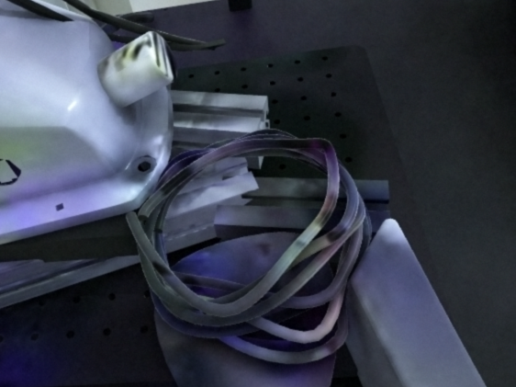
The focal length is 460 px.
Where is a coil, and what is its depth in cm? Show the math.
Position in the image: (149, 216)
Edge pixels: (223, 140), (293, 362)
Apparent size = √((293 - 223)² + (362 - 140)²) = 233 px
Actual size ≈ 12.4 cm
Distance = focal length × actual size / apparent size = 460 × 12.4 / 233 = 24.5 cm
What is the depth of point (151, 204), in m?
0.244
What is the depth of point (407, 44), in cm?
44.3
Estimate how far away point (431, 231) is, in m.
0.325
